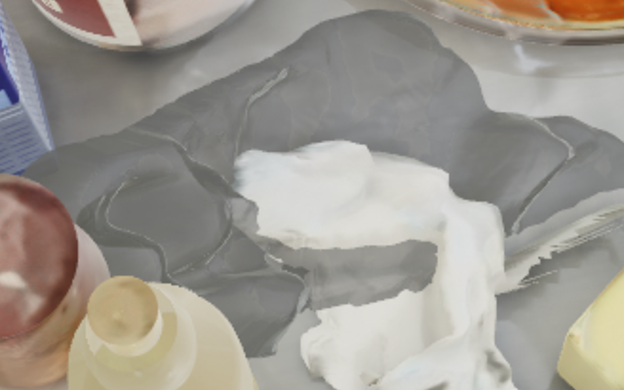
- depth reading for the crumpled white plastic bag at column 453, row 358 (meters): 1.169
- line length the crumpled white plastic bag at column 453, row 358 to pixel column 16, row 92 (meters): 0.257
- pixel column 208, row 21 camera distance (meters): 1.254
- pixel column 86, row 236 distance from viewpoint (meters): 1.143
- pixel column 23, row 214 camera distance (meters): 1.091
